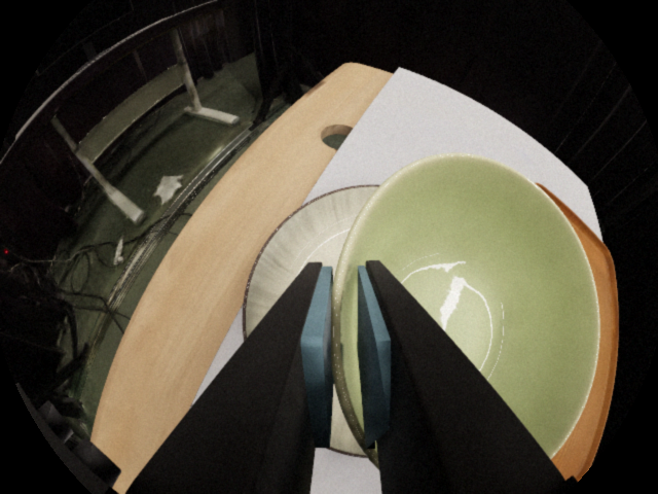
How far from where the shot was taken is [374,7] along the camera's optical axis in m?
0.74

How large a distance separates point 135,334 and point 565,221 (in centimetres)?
30.8

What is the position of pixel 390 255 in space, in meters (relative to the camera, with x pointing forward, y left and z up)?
(0.105, -0.028, -0.004)

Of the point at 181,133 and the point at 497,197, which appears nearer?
the point at 497,197

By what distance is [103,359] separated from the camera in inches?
23.59

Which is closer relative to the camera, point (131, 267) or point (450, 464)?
point (450, 464)

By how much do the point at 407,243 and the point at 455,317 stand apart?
4.7 centimetres

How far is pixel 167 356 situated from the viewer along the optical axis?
0.15m

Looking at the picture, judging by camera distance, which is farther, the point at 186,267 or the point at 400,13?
the point at 400,13

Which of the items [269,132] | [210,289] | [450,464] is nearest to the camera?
[450,464]

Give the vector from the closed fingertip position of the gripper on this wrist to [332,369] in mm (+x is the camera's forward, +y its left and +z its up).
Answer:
(-23, 4, -7)

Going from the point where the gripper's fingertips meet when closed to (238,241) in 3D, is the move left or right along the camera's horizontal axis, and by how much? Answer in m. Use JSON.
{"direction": "left", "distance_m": 0.085}

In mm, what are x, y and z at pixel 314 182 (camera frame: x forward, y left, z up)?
(228, 15, 64)

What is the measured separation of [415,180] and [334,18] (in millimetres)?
1534

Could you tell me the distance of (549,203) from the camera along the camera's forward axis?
72 millimetres

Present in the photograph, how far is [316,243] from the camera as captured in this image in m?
0.17

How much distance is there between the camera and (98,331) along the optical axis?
602mm

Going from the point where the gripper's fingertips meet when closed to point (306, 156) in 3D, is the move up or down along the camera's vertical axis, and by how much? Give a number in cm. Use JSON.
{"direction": "up", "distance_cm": 11.6}

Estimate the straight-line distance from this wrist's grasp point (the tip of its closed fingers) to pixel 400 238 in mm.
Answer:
49

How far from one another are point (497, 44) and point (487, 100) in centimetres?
36.7

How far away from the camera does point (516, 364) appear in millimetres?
84

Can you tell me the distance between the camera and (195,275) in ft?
0.59

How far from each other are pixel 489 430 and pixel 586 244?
0.44m

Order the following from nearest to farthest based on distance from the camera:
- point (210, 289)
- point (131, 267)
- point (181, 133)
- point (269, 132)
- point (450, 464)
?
point (450, 464)
point (210, 289)
point (269, 132)
point (131, 267)
point (181, 133)

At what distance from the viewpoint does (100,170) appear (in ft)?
3.29

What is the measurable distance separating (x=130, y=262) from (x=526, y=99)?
7.252 feet

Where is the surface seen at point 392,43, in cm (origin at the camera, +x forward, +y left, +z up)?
(91.5, -34.4, 110.4)
